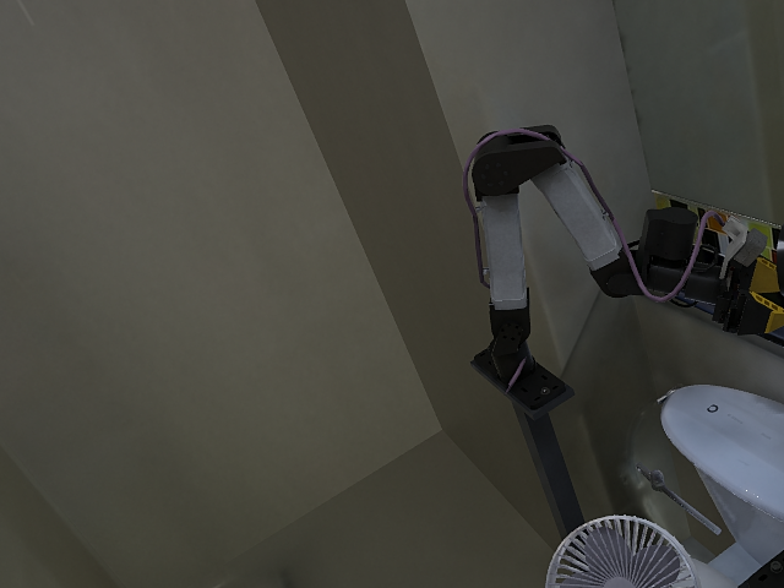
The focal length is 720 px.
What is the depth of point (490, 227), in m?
1.060
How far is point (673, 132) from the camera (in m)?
1.275
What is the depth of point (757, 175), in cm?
114.6
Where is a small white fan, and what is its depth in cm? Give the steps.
Location: (654, 572)
Edges: (556, 551), (686, 551)
Size in pixels = 686 - 556 = 130 px
Actual size ≈ 18.7 cm
Depth = focal length * actual size / size in pixels = 720 * 18.7 / 130 = 103.6 cm
